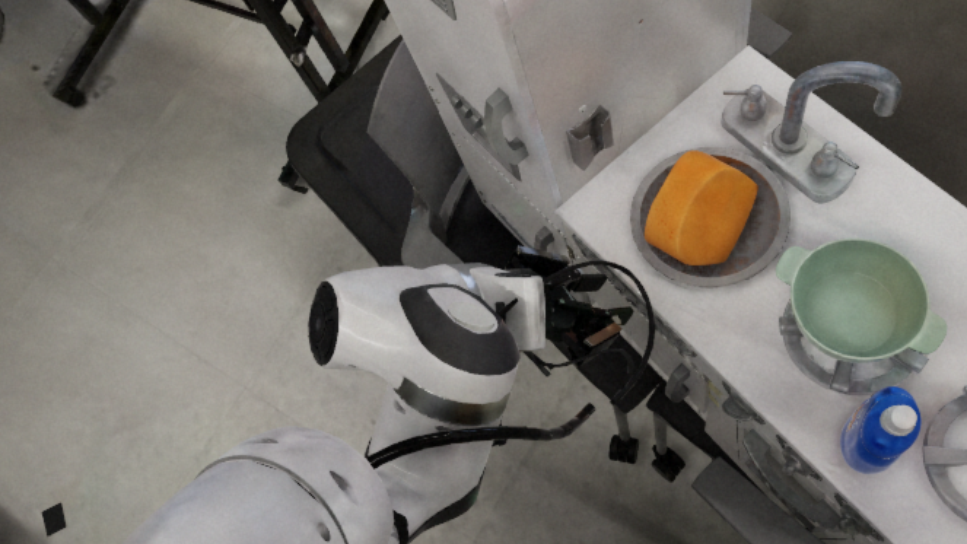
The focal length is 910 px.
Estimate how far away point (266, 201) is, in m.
2.159
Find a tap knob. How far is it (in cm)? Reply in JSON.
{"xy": [748, 104], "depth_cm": 98.1}
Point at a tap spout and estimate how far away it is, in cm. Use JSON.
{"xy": [855, 72], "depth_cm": 84.1}
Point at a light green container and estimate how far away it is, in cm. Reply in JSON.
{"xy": [848, 282], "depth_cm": 89.7}
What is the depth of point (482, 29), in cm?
76.6
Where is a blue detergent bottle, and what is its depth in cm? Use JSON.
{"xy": [871, 458], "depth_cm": 79.6}
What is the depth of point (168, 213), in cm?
220.7
